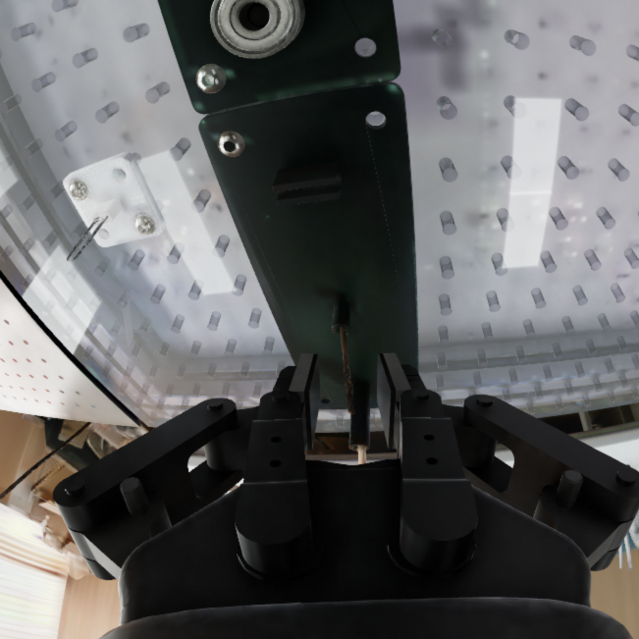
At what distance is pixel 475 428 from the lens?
0.100 meters

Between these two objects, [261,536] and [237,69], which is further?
[237,69]

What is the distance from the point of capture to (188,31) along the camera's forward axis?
94 millimetres

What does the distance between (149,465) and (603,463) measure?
10.4 cm

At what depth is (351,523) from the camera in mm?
64

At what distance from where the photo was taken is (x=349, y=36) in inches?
3.68

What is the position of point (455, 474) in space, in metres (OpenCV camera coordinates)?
(0.025, 0.030, 0.066)

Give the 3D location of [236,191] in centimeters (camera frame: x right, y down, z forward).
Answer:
(-3.2, -4.8, 13.9)

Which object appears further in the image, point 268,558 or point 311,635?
point 268,558

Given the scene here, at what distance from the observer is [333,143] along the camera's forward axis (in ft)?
0.397

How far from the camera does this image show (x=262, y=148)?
0.409 ft

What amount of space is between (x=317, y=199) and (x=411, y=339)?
98 mm

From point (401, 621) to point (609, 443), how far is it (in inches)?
25.08

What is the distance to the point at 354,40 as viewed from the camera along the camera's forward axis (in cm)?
9.4

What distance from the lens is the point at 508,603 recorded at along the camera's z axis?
0.075ft

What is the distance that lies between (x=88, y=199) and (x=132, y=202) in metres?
0.023

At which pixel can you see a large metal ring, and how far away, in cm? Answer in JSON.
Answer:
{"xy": [286, 3], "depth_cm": 7.4}

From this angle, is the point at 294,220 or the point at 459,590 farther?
the point at 294,220
